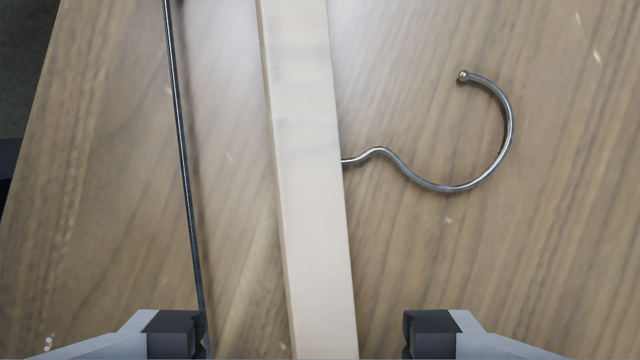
camera proximity the wooden clip hanger at (315, 292) vs the surface at (16, 1) ... the wooden clip hanger at (315, 292)
the surface at (627, 157) depth (from camera) ... 243 millimeters
the surface at (16, 1) distance from the surface at (10, 79) ... 151 millimeters
the surface at (516, 261) z-depth ... 248 millimeters
